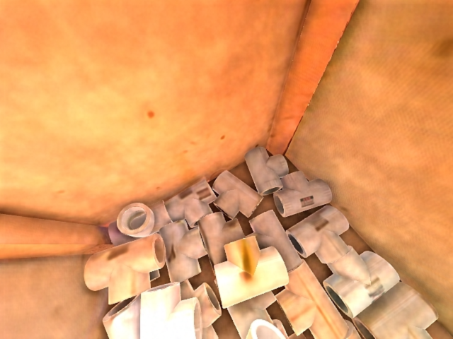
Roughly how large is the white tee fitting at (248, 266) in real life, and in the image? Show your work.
Real size ~ 6.1 cm
Edges: (216, 279), (280, 255)
Size in the image = sqrt((280 - 216)**2 + (279 - 255)**2) = 68 px
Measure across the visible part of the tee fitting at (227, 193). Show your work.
Real size ~ 6.2 cm
Edges: (213, 183), (253, 212)
Size in the image = sqrt((253 - 213)**2 + (212 - 183)**2) = 49 px
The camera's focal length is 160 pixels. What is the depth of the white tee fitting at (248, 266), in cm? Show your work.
Depth = focal length * real size / size in the image = 160 * 6.1 / 68 = 14.4 cm
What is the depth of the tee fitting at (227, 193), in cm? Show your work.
Depth = focal length * real size / size in the image = 160 * 6.2 / 49 = 20.2 cm
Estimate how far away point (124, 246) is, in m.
0.158
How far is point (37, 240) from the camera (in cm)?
11.5
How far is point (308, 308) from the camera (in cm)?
15.2
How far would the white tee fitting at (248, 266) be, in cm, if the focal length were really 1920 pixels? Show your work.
Depth = focal length * real size / size in the image = 1920 * 6.1 / 68 = 172.2 cm
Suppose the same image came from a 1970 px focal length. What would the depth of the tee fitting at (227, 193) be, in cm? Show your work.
Depth = focal length * real size / size in the image = 1970 * 6.2 / 49 = 249.3 cm
